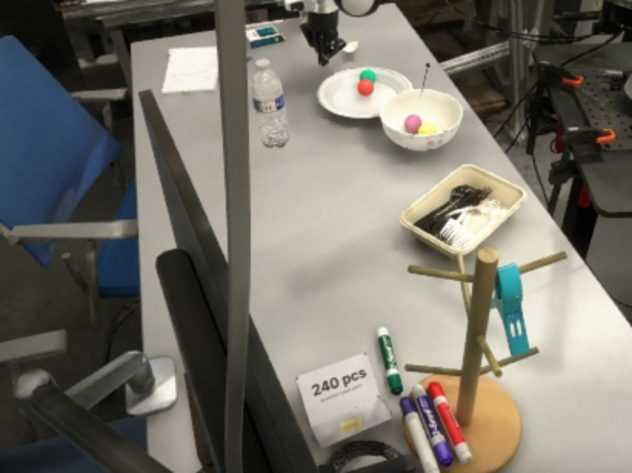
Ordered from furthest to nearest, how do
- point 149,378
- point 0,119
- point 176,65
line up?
1. point 176,65
2. point 0,119
3. point 149,378

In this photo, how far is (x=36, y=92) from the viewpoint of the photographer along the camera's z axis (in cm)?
162.2

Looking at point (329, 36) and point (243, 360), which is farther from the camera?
point (329, 36)

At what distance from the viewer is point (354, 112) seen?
1496 millimetres

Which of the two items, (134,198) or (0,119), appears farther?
(134,198)

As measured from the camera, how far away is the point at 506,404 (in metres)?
0.91

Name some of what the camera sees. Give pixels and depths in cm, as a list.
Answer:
- chair [28, 143]: 157.3 cm
- wooden mug tree stand [469, 393]: 83.5 cm
- small box [252, 36]: 177.0 cm
- white rectangular sheet [191, 71]: 168.9 cm
- white box [326, 407]: 90.8 cm
- blue marker [437, 441]: 86.2 cm

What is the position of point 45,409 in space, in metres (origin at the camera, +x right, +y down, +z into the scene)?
(-0.265, 0.170, 0.663)

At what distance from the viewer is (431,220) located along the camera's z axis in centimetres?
118.9

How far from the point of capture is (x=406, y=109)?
1437 millimetres

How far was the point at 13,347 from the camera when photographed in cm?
119.4

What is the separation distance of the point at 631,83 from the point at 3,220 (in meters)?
1.33

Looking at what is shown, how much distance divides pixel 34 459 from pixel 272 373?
1.09 meters

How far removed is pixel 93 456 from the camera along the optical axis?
609 millimetres

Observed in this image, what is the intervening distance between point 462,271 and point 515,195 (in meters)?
0.47

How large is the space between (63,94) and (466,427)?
1322mm

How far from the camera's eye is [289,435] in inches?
13.32

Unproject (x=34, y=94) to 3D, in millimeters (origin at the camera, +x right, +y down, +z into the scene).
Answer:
(-675, -343, 1617)
